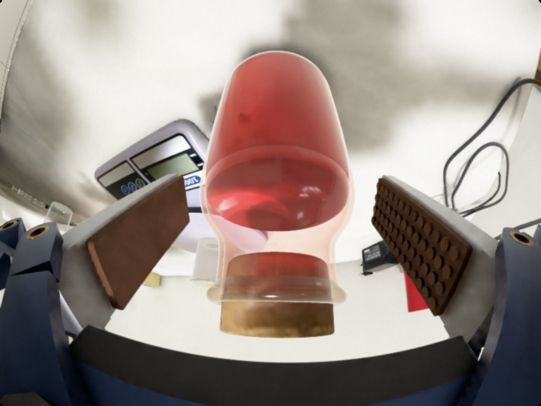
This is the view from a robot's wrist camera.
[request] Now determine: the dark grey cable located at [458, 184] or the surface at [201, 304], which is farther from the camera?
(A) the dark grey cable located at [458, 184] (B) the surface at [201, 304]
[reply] B
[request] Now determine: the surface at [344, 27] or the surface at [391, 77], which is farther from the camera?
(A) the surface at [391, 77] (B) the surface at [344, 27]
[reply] A
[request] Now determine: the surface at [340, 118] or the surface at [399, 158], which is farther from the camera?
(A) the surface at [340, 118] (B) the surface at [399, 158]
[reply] B
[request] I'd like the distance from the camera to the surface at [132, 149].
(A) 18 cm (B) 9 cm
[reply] A
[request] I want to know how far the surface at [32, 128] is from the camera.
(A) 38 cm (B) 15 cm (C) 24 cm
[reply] B
